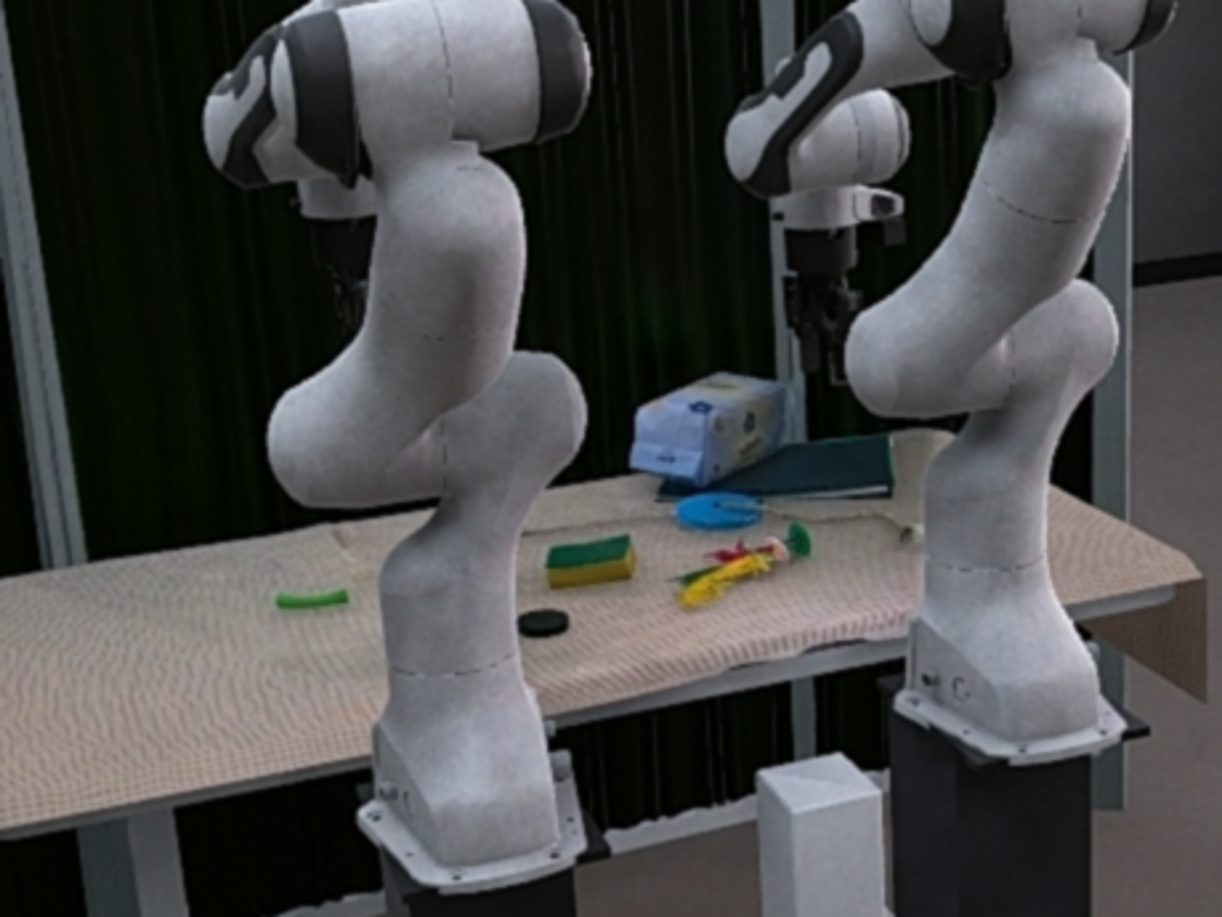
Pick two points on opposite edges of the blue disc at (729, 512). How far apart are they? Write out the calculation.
Real span ≈ 10.2 cm
Edge pixels: (678, 512), (762, 512)
Apparent span = 762 − 678 = 84 px
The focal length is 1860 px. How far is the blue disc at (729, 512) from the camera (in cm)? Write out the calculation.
Depth = focal length × real span ÷ apparent span = 1860 × 10.2 ÷ 84 = 225.9 cm
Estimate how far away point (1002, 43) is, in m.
1.422
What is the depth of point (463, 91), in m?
1.244
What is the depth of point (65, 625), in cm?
205.1
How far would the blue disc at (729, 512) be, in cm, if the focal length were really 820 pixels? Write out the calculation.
Depth = focal length × real span ÷ apparent span = 820 × 10.2 ÷ 84 = 99.6 cm
